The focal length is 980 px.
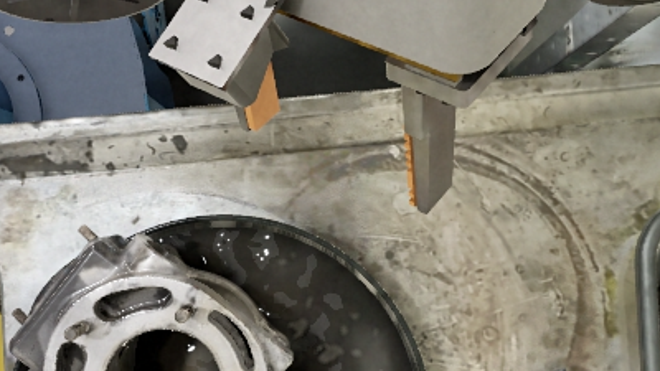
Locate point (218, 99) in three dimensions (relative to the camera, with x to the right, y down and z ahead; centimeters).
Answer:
(-17.3, -13.5, 154.0)

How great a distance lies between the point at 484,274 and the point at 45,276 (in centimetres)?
30.9

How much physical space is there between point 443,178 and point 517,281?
1.292 ft

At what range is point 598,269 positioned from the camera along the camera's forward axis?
0.694m

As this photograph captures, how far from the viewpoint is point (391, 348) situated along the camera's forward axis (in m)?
0.672

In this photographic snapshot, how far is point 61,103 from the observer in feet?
4.175

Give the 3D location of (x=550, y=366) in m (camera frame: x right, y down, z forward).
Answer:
(0.156, 0.129, 0.690)

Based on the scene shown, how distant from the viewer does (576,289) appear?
69.4 centimetres

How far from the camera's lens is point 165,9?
1.552 m

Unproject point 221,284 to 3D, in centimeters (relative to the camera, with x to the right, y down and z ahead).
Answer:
(-6.9, 6.3, 64.0)

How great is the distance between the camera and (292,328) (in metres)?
0.674

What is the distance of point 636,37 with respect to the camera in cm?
106.4

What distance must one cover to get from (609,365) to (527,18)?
488 millimetres

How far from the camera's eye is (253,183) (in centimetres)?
70.5

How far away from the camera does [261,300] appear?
67.7 cm
